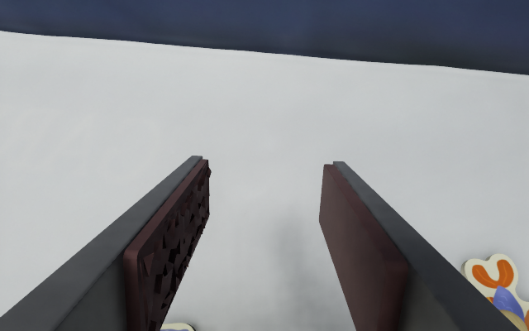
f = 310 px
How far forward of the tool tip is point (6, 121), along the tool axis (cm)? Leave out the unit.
10.8
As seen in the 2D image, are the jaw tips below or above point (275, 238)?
above
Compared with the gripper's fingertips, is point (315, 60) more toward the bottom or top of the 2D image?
top
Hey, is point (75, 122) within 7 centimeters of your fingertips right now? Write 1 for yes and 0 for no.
0
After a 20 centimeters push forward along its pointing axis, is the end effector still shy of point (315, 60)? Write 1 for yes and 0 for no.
0
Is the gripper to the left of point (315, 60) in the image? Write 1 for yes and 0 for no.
1
